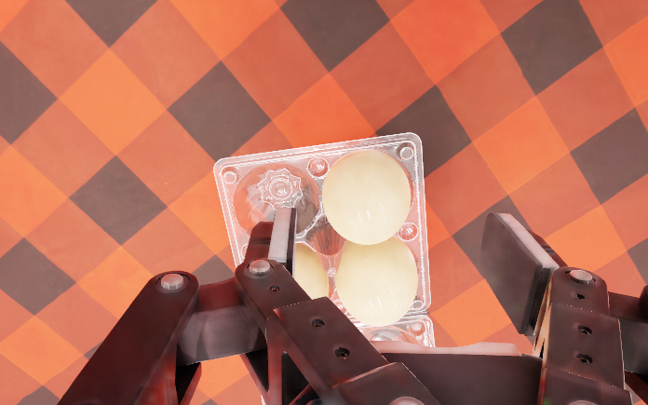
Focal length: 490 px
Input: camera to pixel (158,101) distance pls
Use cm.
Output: 26.5 centimetres
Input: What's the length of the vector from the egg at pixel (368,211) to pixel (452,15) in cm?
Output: 11.4 centimetres
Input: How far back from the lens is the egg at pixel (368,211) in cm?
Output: 22.0 centimetres
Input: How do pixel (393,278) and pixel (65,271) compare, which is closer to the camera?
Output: pixel (393,278)
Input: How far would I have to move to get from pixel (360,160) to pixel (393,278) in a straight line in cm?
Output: 6.0 centimetres
